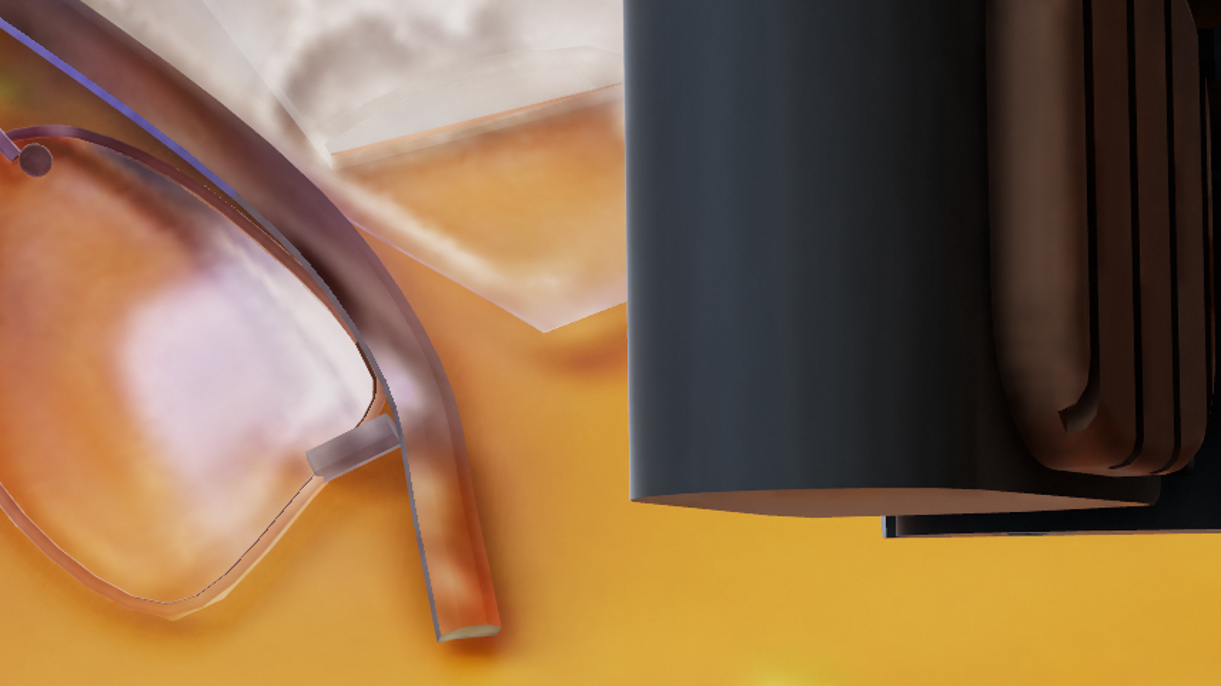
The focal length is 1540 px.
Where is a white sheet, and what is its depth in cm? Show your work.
Location: (390, 123)
Edge pixels: (329, 140), (578, 72)
Size in the image = sqrt((578 - 329)**2 + (140 - 72)**2) = 258 px
Real size ~ 3.3 cm
Depth = focal length * real size / size in the image = 1540 * 3.3 / 258 = 19.7 cm
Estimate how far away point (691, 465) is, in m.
0.044
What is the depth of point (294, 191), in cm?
15.6
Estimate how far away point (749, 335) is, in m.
0.043
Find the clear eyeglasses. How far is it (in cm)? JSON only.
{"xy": [87, 293], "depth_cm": 17.0}
